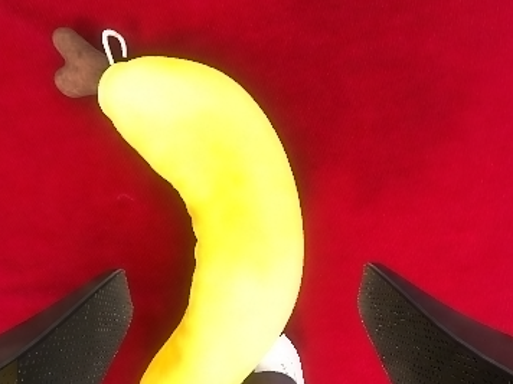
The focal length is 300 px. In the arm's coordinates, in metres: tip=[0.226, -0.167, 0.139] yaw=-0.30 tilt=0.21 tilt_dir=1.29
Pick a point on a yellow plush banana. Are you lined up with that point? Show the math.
Yellow plush banana: pixel (258, 197)
Going straight down, the gripper lands at: (249, 247)
Offset right in the picture ≈ 0.004 m
Offset up in the picture ≈ 0.035 m
Picture right, in the arm's axes = (cos(yaw), sin(yaw)) = (cos(-0.30), sin(-0.30)) = (0.955, -0.296)
Picture up, in the arm's axes = (-sin(yaw), cos(yaw)) = (0.296, 0.955)
Move = offset right * picture right + offset up * picture up = 0.004 * (0.955, -0.296) + 0.035 * (0.296, 0.955) = (0.014, 0.032) m
Goal = tip + move = (0.226, -0.167) + (0.014, 0.032) = (0.240, -0.135) m
Distance to move = sqrt(0.014^2 + 0.032^2) = 0.035 m
Lined up (within 0.02 m)? 0.035 >= 0.02, so no
